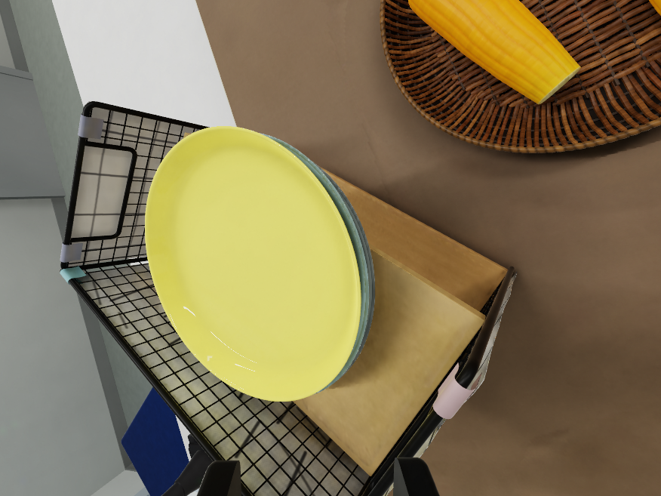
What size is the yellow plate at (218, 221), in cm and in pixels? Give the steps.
True size ≈ 18.4 cm
Edges: (188, 135), (317, 392)
Apparent size = √((317 − 188)² + (392 − 135)²) = 288 px
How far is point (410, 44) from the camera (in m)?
0.317
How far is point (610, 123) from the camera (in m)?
0.245
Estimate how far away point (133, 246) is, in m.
0.324
